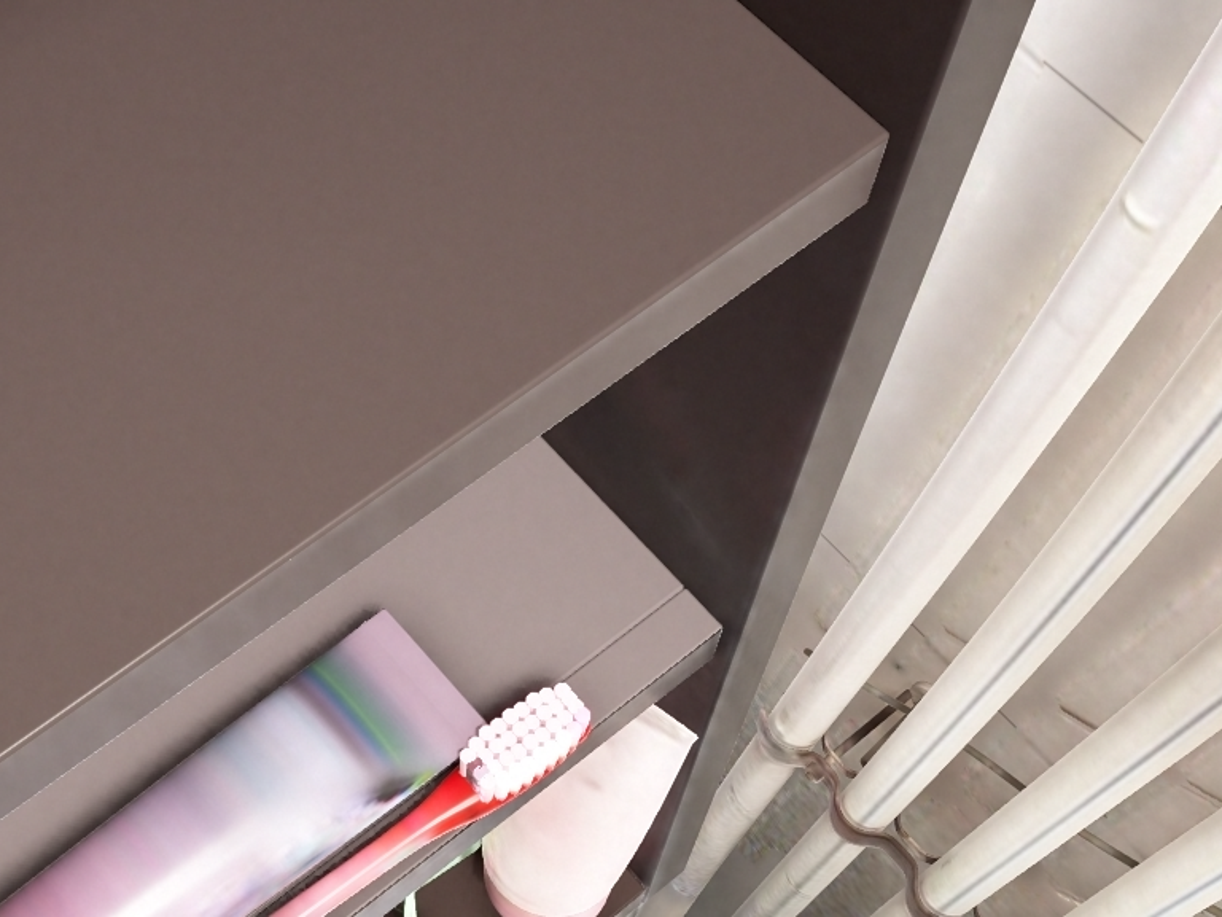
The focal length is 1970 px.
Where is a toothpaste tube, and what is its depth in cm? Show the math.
Pixel: (326, 726)
Opposite edges: (187, 756), (286, 886)
Size in pixels = sqrt((286 - 187)^2 + (886 - 756)^2) = 163 px
Actual size: about 3.1 cm
Depth = focal length * actual size / size in pixels = 1970 * 3.1 / 163 = 37.5 cm
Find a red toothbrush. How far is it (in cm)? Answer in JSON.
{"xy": [519, 758], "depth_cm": 38.0}
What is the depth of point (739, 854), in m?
1.227
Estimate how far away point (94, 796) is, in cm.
39.3
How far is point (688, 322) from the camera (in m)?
0.267
